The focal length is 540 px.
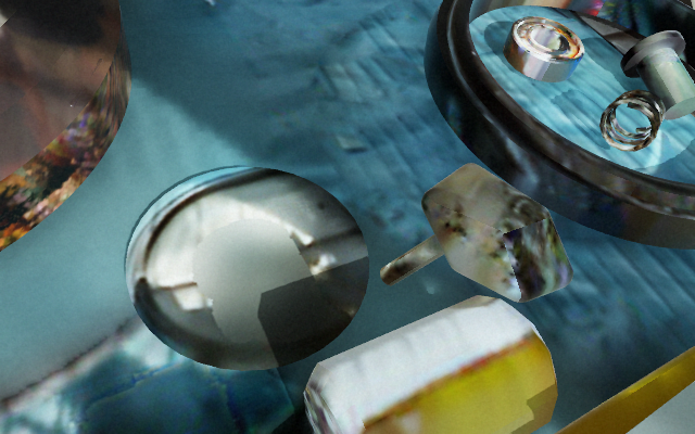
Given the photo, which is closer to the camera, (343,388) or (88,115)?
(343,388)

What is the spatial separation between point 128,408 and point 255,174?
0.254 feet

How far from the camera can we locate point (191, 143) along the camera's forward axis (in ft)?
0.595

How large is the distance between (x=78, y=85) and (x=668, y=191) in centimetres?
18.1

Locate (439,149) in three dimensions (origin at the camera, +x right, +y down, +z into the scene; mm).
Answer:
(34, -25, 200)

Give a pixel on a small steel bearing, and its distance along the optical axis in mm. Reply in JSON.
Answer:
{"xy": [553, 59], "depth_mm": 226}

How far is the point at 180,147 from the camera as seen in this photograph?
7.08 inches

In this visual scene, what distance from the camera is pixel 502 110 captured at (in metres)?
0.186

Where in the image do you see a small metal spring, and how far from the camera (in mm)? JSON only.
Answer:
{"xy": [647, 98], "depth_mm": 203}

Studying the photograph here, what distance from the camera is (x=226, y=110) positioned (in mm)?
193

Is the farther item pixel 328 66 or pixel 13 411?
pixel 328 66

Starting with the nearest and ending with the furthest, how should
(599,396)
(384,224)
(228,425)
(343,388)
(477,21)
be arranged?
1. (343,388)
2. (228,425)
3. (599,396)
4. (384,224)
5. (477,21)

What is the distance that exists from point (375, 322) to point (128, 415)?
67 millimetres

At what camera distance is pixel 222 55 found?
210mm

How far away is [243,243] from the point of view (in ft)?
0.514

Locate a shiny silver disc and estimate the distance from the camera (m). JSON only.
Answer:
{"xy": [267, 275], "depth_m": 0.152}

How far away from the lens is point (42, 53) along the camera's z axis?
0.143 m

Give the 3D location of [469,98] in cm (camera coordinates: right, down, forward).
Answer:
(4.3, -4.2, 19.1)

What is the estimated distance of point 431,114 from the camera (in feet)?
0.693
